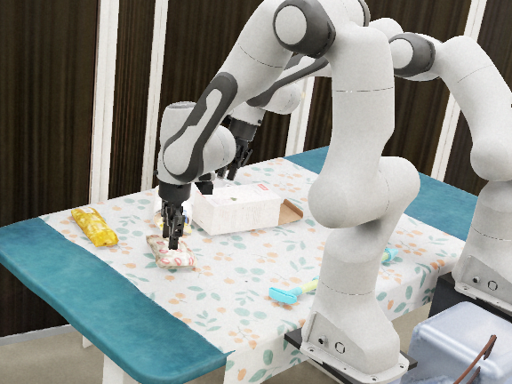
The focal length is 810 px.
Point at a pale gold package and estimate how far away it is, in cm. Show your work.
Location: (161, 247)
Opposite edges: (151, 251), (192, 251)
Apparent size = 192 - 151 = 41 px
Physical size ~ 9.8 cm
Depth = focal length * physical size / apparent size = 810 * 9.8 / 41 = 193.6 cm
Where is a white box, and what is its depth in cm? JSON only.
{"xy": [255, 197], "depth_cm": 207.9}
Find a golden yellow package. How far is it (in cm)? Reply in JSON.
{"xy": [106, 237], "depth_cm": 194.4}
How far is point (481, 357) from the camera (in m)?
1.602
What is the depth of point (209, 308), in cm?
173.4
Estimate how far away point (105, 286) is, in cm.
178.4
